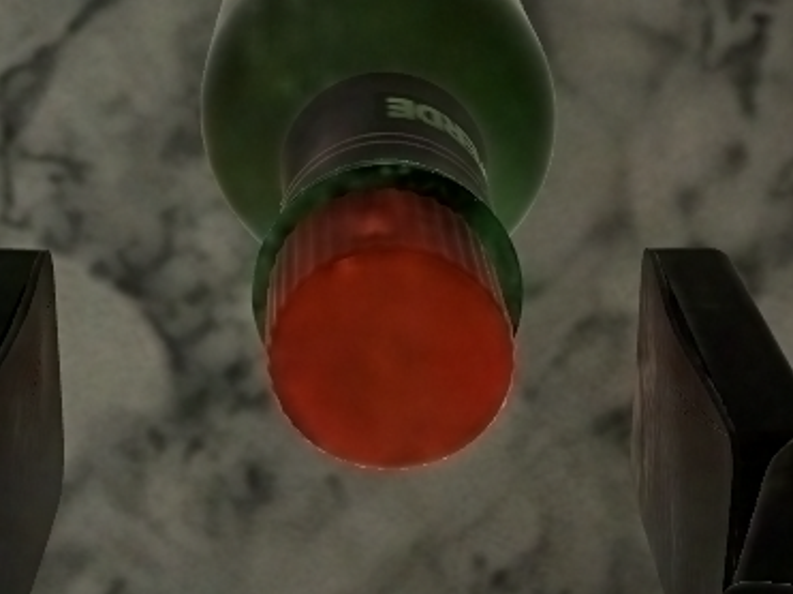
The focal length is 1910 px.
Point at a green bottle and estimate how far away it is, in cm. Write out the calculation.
Position in the image: (381, 18)
Edge pixels: (200, 103), (553, 91)
Span in pixels = sqrt((553 - 200)**2 + (103 - 91)**2) = 353 px
Physical span ~ 4.6 cm
Depth = focal length * physical span / span in pixels = 1910 * 4.6 / 353 = 24.9 cm
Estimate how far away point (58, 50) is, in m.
0.350
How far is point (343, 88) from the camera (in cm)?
22.7
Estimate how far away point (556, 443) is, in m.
0.372
